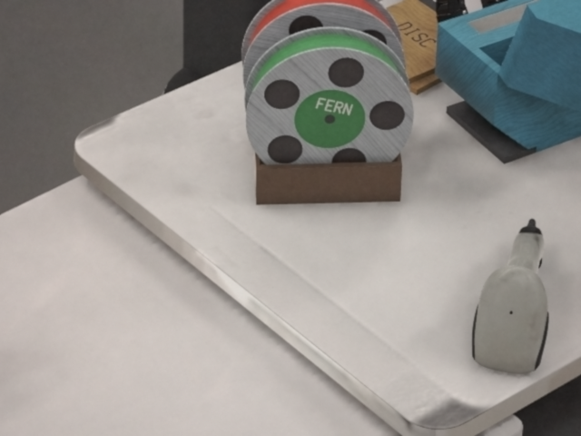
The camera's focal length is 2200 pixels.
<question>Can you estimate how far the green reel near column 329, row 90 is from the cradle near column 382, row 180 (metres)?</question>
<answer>0.12</answer>
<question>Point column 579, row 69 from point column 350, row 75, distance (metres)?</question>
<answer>0.23</answer>
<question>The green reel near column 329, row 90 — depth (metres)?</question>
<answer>2.21</answer>
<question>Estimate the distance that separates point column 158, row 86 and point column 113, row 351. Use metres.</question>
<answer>1.67</answer>
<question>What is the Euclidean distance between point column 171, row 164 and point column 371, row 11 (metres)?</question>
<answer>0.27</answer>
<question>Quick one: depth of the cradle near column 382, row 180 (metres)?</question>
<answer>2.27</answer>
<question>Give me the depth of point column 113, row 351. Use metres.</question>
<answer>2.16</answer>
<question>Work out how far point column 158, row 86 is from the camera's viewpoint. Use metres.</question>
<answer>3.79</answer>
